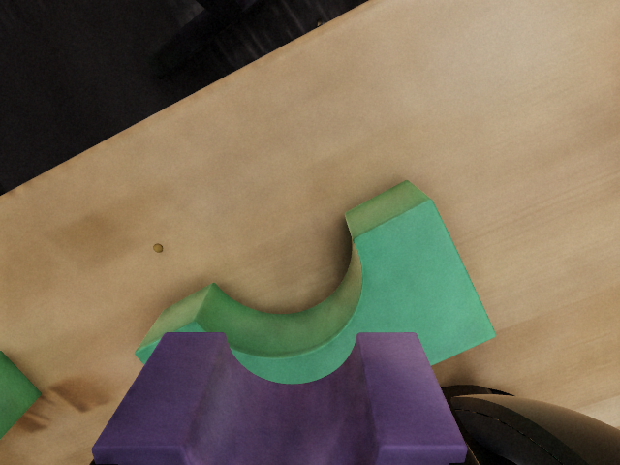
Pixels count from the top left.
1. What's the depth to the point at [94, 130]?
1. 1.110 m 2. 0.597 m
1. 1.110 m
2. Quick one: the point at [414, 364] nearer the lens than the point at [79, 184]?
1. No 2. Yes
2. Yes
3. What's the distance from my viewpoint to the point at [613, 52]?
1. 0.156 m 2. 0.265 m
1. 0.156 m
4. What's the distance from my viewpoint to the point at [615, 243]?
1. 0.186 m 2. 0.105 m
1. 0.186 m
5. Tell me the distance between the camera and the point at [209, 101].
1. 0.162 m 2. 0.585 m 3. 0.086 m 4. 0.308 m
1. 0.162 m
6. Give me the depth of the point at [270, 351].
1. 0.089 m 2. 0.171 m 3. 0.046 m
2. 0.171 m
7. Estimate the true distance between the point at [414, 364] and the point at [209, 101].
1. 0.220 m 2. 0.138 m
2. 0.138 m
